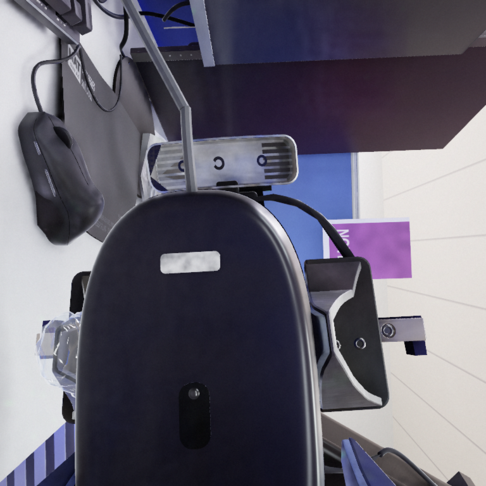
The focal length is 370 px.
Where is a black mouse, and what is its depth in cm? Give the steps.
Pixel: (48, 165)
Endpoints: (49, 114), (76, 239)
Apparent span = sqrt((76 - 49)^2 + (239 - 114)^2) = 128 px
True span ≈ 10.9 cm
Distance from the camera = focal length * true span / apparent span = 370 * 10.9 / 128 = 31.5 cm
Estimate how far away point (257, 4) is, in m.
0.407
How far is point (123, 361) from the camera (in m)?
0.074
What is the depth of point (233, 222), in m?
0.080
